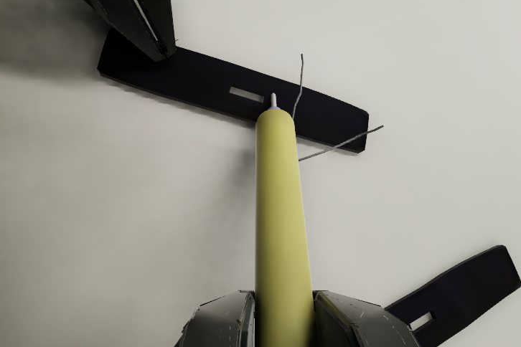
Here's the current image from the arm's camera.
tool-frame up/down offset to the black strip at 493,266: 0.025 meters down.
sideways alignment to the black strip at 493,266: 0.082 meters right.
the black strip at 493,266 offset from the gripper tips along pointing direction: 0.062 meters.
